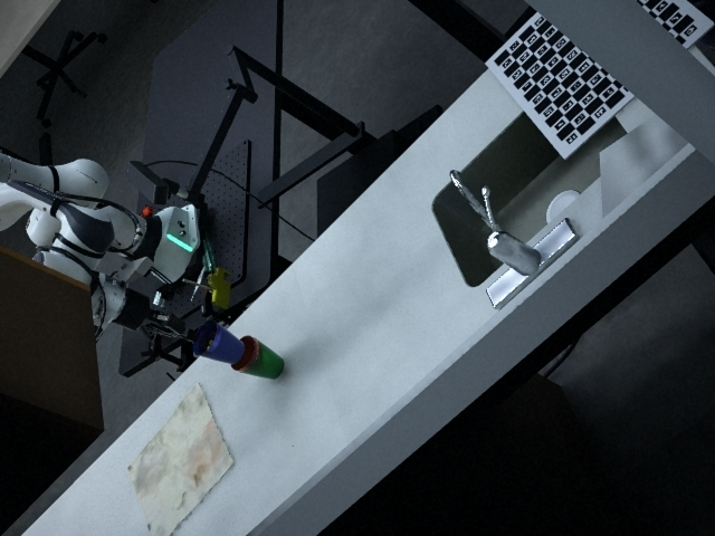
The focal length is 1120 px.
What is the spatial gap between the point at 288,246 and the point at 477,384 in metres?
2.33

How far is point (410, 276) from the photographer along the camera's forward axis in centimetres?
218.7

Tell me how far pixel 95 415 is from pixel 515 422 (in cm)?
111.1

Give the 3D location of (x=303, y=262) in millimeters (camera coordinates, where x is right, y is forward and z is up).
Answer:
(-119, 2471, 11)

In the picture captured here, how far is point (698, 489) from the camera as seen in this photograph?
8.380ft

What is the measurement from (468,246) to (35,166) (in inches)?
41.91

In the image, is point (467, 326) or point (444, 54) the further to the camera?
point (444, 54)

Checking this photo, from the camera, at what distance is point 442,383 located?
1.88m

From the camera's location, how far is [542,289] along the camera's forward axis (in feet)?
5.86

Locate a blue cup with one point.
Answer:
(213, 331)

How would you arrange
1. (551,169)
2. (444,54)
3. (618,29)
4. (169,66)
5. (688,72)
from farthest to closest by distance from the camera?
(444,54), (169,66), (551,169), (688,72), (618,29)

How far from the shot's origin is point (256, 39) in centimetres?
322.3

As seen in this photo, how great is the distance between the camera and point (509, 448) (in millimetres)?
2452

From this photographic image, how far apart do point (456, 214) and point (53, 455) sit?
931mm

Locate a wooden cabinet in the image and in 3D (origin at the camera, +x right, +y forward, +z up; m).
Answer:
[72,280], at (-0.509, 2.003, -0.023)

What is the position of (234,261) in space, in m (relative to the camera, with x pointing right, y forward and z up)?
(-0.307, 2.796, 0.015)

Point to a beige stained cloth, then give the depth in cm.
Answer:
(168, 470), 252.2 cm

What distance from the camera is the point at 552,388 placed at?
2911 millimetres

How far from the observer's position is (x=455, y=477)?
2170mm

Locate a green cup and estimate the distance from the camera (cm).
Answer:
(264, 362), 232.0 cm
